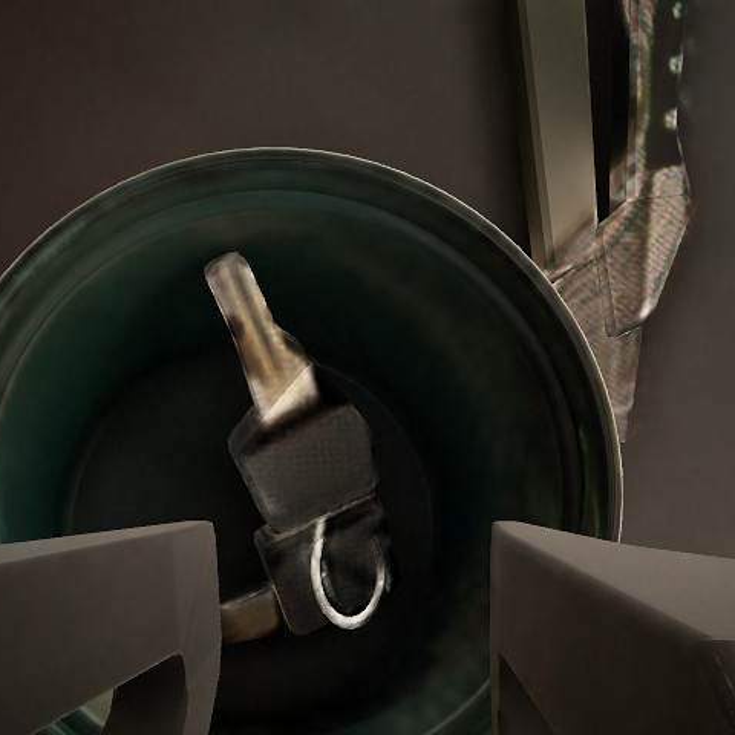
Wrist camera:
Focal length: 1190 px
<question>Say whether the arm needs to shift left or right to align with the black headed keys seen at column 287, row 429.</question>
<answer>left</answer>
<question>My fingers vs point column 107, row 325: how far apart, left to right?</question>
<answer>left: 3.6 centimeters</answer>
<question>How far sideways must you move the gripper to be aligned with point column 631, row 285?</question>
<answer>right: 4.2 centimeters</answer>
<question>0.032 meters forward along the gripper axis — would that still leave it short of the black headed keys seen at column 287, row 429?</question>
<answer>yes</answer>
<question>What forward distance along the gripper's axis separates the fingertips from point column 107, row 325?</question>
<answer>5.4 centimeters</answer>
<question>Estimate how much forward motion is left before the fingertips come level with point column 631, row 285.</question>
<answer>10.7 centimeters</answer>
